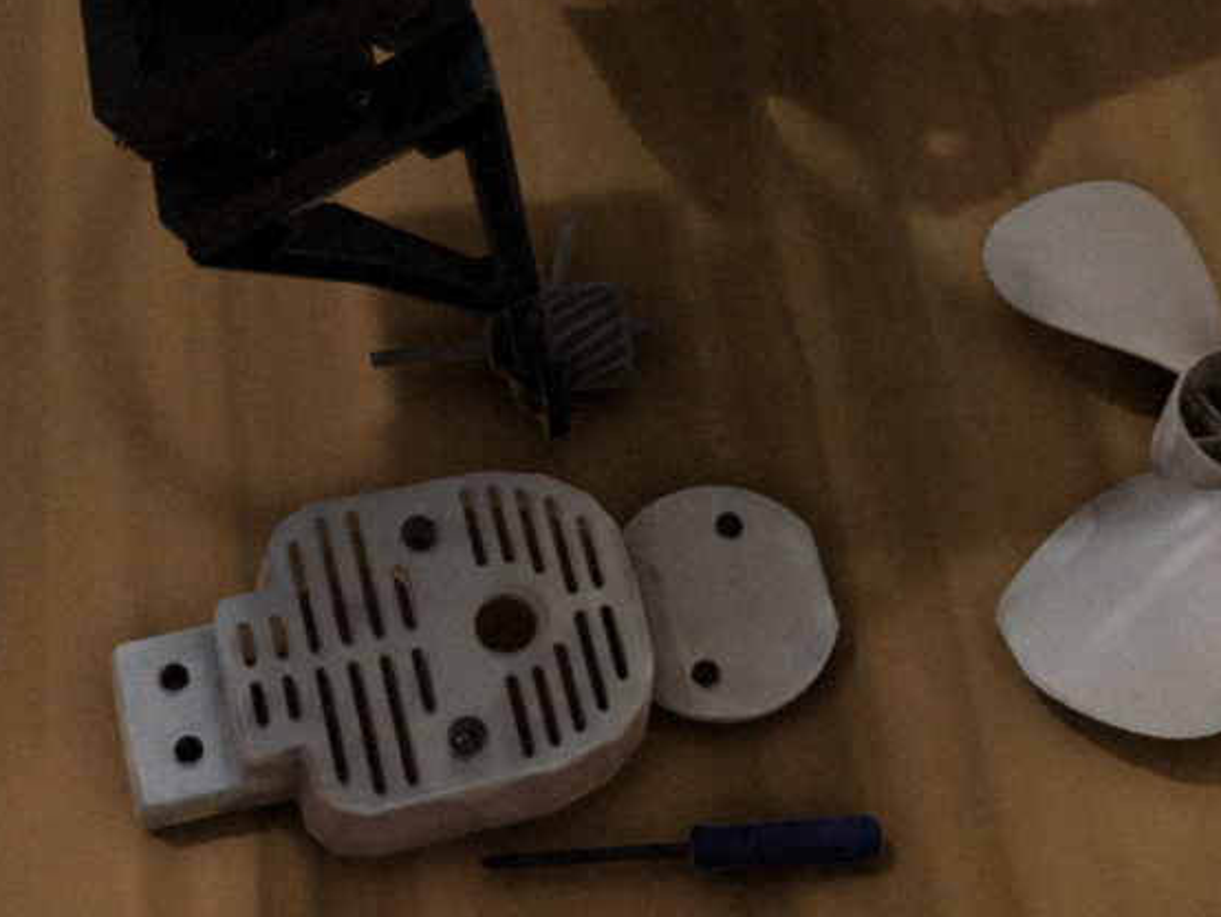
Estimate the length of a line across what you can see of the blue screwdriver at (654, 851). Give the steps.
Physical size ≈ 8.5 cm
Edge pixels: (480, 864), (883, 835)
Size in the image = √((883 − 480)² + (864 − 835)²) = 404 px
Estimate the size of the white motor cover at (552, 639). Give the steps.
Physical size ≈ 15.6 cm
Edge pixels: (119, 724), (826, 586)
Size in the image = √((826 − 119)² + (724 − 586)²) = 720 px
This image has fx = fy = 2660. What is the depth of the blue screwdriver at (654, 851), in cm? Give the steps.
Distance = focal length × physical size / size in the image = 2660 × 8.5 / 404 = 56.0 cm
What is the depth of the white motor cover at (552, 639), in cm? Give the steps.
Distance = focal length × physical size / size in the image = 2660 × 15.6 / 720 = 57.6 cm
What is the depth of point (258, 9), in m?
0.477
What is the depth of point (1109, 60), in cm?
70.9
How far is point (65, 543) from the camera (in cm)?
59.7
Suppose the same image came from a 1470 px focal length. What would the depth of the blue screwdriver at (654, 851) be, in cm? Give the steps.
Distance = focal length × physical size / size in the image = 1470 × 8.5 / 404 = 30.9 cm
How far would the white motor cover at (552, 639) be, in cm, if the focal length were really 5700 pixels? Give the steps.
Distance = focal length × physical size / size in the image = 5700 × 15.6 / 720 = 123.5 cm
